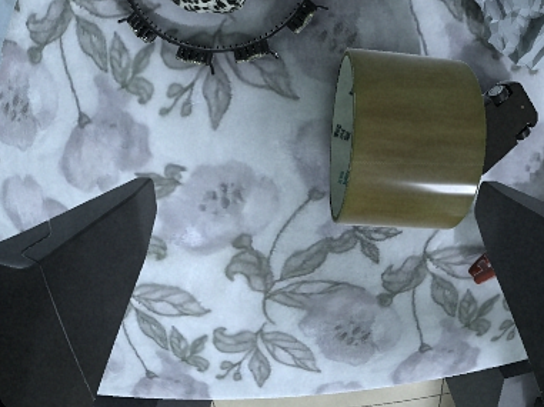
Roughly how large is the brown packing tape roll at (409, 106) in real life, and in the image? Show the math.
Real span ~ 7.8 cm
Opposite edges: (403, 228), (412, 54)
Span in pixels = sqrt((412 - 403)**2 + (228 - 54)**2) = 174 px
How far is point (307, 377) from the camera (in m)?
0.302
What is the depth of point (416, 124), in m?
0.166
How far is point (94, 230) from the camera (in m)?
0.080
